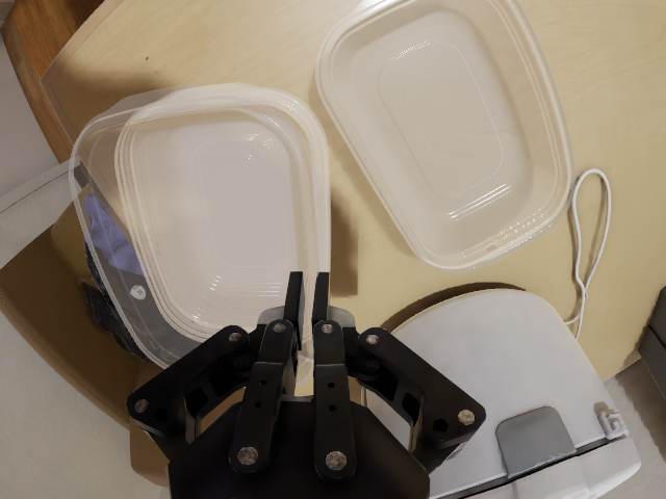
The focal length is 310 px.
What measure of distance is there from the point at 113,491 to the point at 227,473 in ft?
3.52

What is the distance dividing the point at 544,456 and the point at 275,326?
0.18 m

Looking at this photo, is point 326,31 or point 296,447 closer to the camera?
point 296,447

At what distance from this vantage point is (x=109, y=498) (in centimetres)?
56.4

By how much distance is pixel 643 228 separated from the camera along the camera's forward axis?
270 mm

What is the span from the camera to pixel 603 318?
1.154 ft

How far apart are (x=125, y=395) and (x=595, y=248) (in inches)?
46.31

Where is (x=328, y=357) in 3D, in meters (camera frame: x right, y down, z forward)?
(-0.002, 0.040, 0.112)

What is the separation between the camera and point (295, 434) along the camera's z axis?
87 millimetres

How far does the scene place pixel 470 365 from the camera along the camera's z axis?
21.7 centimetres

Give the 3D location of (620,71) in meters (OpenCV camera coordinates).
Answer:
(0.286, -0.177, 0.181)

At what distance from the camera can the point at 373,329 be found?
12.4 cm

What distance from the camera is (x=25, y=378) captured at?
0.52m

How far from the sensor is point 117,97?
0.21m

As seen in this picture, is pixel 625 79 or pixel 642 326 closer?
pixel 625 79

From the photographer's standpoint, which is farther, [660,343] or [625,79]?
[660,343]

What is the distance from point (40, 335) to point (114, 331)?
0.776ft
